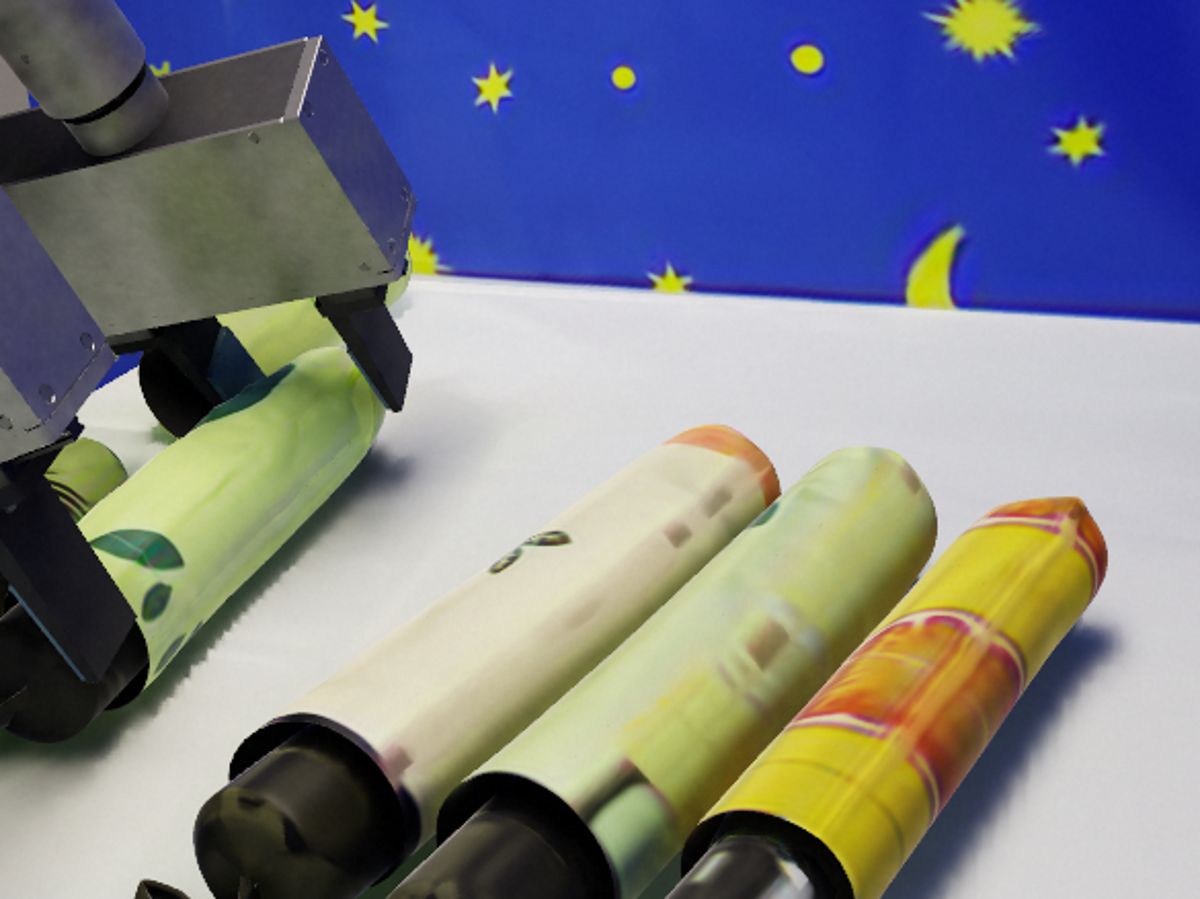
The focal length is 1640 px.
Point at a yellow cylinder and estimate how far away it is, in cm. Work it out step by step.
Position in the image: (858, 754)
Opposite edges: (845, 661), (976, 763)
Size in the image = sqrt((976 - 845)**2 + (763 - 661)**2) = 166 px
Real size ~ 4.3 cm
Depth = focal length * real size / size in the image = 1640 * 4.3 / 166 = 42.5 cm
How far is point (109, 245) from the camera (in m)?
0.610
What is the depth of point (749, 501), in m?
0.557
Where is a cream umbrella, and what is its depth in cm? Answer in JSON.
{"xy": [304, 865], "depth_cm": 39.5}
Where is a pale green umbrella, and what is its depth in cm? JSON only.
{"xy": [495, 883], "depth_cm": 37.4}
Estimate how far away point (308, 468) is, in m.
0.629
